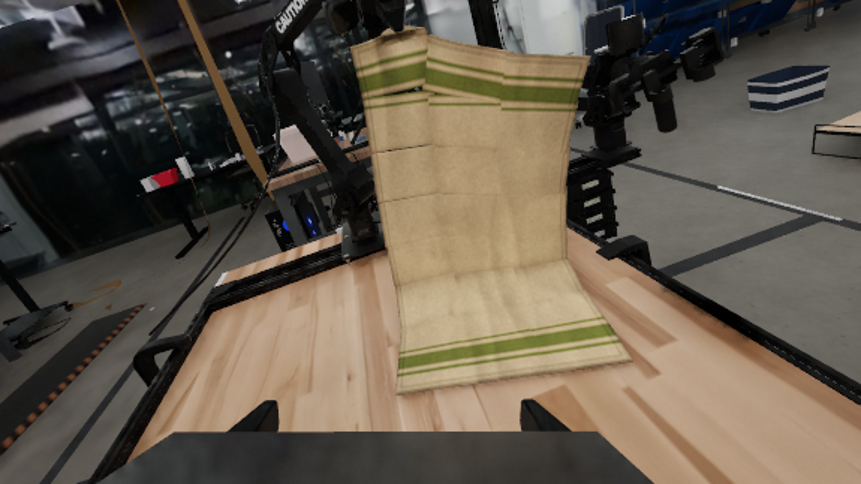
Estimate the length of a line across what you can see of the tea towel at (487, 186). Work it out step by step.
Real size ≈ 38.9 cm
Edges: (468, 43), (514, 379)
Size in the image = √((514 − 468)² + (379 − 43)²) = 339 px
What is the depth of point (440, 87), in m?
0.44
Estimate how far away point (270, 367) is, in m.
0.54
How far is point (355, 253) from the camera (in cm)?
74.5
